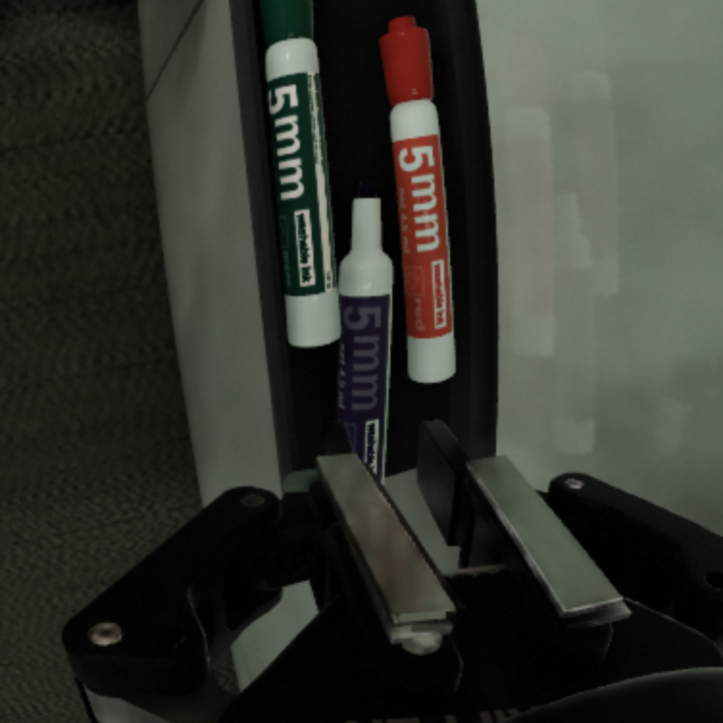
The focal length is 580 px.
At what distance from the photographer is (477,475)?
0.120m

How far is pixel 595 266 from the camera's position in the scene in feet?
0.511

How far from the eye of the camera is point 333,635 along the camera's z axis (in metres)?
0.084

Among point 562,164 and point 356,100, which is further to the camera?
point 356,100

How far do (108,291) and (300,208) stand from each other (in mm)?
917

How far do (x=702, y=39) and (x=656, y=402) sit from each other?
92 millimetres

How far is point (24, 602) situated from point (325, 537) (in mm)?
1232

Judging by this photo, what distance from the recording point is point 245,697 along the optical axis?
7.1cm

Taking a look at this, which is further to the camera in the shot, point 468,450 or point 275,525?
point 468,450

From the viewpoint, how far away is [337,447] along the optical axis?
0.502ft

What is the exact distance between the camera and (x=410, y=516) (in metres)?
0.293

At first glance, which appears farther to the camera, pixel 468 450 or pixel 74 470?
pixel 74 470

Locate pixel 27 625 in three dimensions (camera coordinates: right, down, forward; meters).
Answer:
(-0.709, 0.575, 1.020)

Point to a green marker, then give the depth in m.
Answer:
(312, 254), 0.166 m

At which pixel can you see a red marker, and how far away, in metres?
(422, 264), 0.185 metres

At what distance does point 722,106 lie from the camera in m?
0.106

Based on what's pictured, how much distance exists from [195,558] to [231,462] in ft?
2.149

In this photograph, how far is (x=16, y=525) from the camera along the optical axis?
971mm

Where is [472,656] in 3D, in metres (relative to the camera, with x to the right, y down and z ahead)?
(0.018, 0.045, 0.080)
